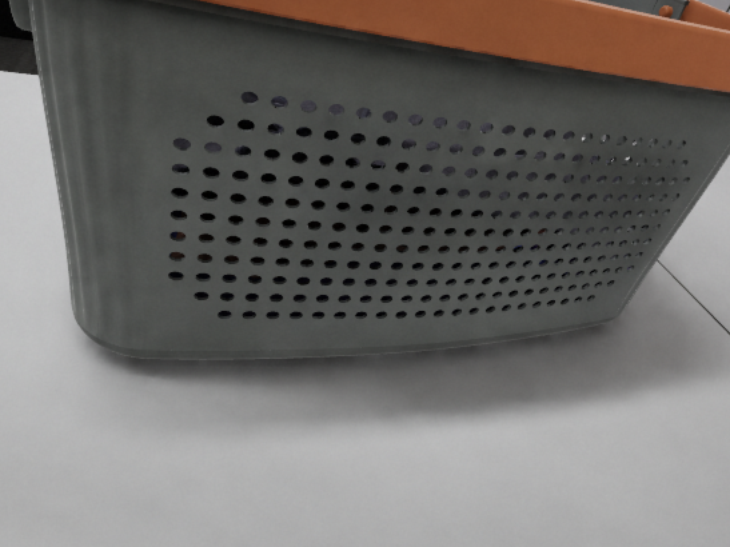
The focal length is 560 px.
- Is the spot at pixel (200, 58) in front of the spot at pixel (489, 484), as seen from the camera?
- Yes
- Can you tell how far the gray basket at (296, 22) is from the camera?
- 17.5 centimeters
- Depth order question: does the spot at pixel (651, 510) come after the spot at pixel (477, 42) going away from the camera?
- Yes
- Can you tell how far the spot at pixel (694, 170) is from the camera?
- 27.9 centimeters
